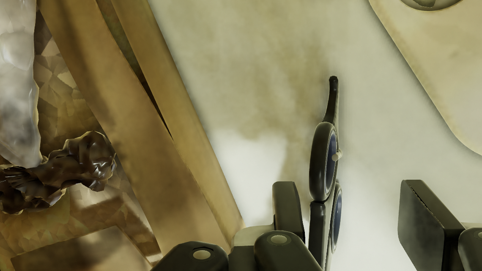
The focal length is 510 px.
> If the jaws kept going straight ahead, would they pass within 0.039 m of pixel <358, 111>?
yes
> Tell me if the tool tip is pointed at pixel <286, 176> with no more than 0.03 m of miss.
yes
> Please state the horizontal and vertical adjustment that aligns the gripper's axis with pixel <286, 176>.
left: 0.015 m, down: 0.012 m
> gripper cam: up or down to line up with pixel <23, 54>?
up
